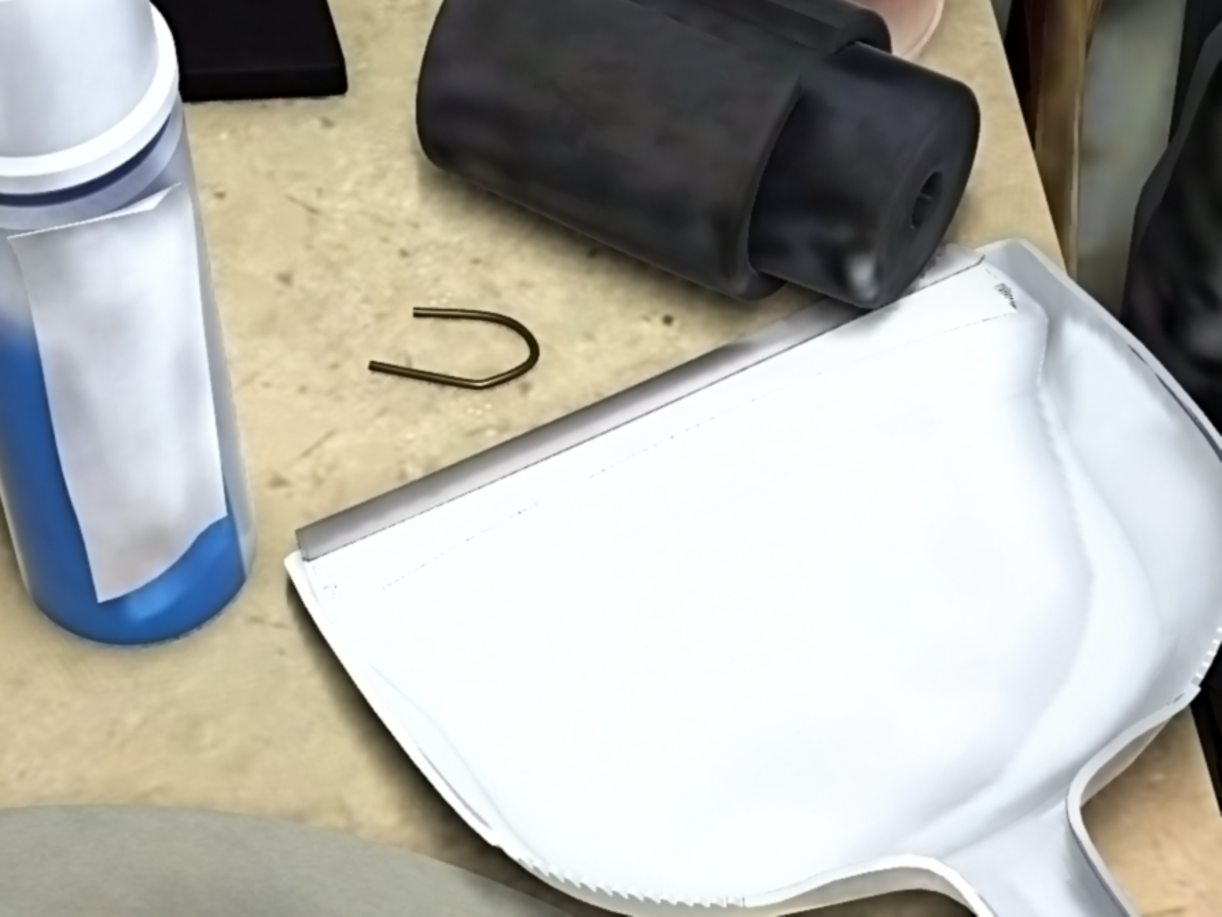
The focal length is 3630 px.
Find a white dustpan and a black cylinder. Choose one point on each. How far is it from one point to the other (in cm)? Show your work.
White dustpan: pixel (647, 569), depth ≈ 103.2 cm
Black cylinder: pixel (794, 95), depth ≈ 103.7 cm
Offset in the image plane ≈ 14.1 cm
Depth offset = 103.7 - 103.2 = 0.5 cm
Distance = √(offset in the image plane² + depth offset²) = √(14.1² + 0.5²) = 14.1 cm
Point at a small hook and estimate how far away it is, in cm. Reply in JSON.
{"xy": [532, 347], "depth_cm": 108.7}
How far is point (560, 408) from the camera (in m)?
1.07
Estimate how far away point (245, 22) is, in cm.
116.4
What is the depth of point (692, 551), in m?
1.03
